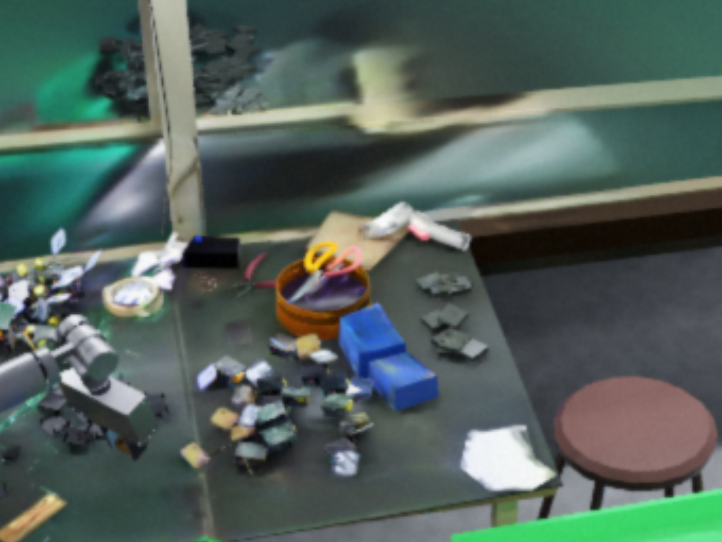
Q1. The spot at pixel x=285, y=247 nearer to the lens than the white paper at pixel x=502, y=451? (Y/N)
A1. N

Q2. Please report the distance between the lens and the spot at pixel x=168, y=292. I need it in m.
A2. 3.45 m, roughly.

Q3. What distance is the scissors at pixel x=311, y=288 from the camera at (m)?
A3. The depth is 3.34 m.

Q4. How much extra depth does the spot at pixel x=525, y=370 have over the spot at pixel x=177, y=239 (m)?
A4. by 0.85 m

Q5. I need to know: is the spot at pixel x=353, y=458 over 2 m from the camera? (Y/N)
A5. Y

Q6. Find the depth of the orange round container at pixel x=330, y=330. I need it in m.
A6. Approximately 3.31 m.

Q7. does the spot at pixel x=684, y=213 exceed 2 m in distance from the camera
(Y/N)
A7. Y

